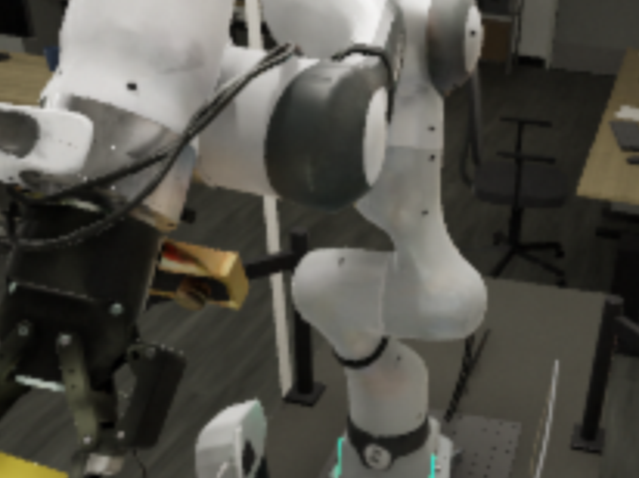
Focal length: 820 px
Say the depth of the surface at (x=187, y=51). -> ~0.512m
camera to the surface at (x=234, y=178) distance pls -> ~0.589m
Give me the range from the camera to the surface at (x=383, y=4). -> ~0.708m
How far away does the surface at (x=355, y=448) sit from the point where this was shot? -> ~1.147m
Depth to the surface at (x=75, y=48), please. -> ~0.509m
How far does the surface at (x=91, y=324) lie from the point of view of this shot? -> ~0.490m
What is the direct line distance between the surface at (x=355, y=448) and the surface at (x=383, y=4)? -> ~0.654m
